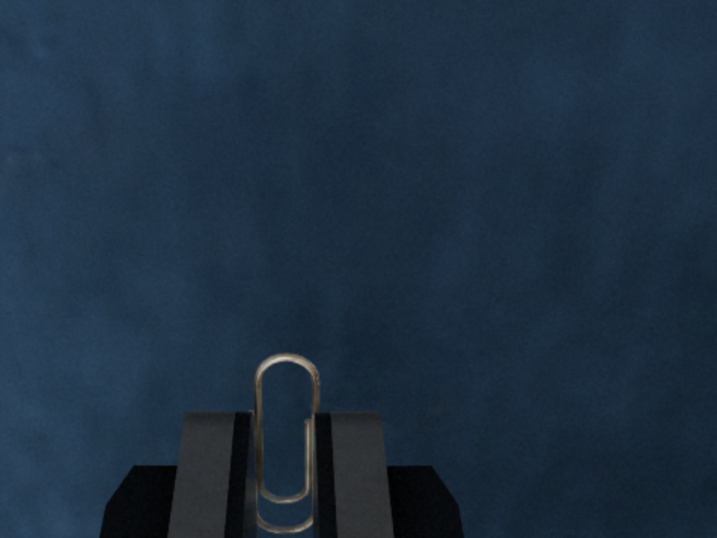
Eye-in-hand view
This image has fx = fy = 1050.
<question>Distance between the surface at (231,321) and the silver paper clip at (258,372) please
(A) 7.7 centimetres (B) 80.2 centimetres (C) 16.8 centimetres (D) 36.7 centimetres</question>
<answer>(A)</answer>
<question>Say the depth of the silver paper clip at (258,372).
(A) 83.9 centimetres (B) 10.4 centimetres (C) 41.8 centimetres (D) 20.8 centimetres</question>
<answer>(B)</answer>
<question>depth of the surface at (57,368)
(A) 1.9 centimetres (B) 8.6 centimetres (C) 18.5 centimetres (D) 4.0 centimetres</question>
<answer>(C)</answer>
<question>Find the distance between the surface at (672,461) and the surface at (38,73).
(A) 29.0 centimetres (B) 13.8 centimetres (C) 6.5 centimetres</question>
<answer>(B)</answer>
<question>Estimate the distance from the camera to the surface at (38,73).
(A) 14.9 centimetres (B) 36.6 centimetres (C) 23.4 centimetres (D) 57.4 centimetres</question>
<answer>(A)</answer>
<question>Distance between the surface at (457,177) and the surface at (57,368) please
(A) 7.9 centimetres (B) 3.4 centimetres (C) 5.2 centimetres</question>
<answer>(A)</answer>
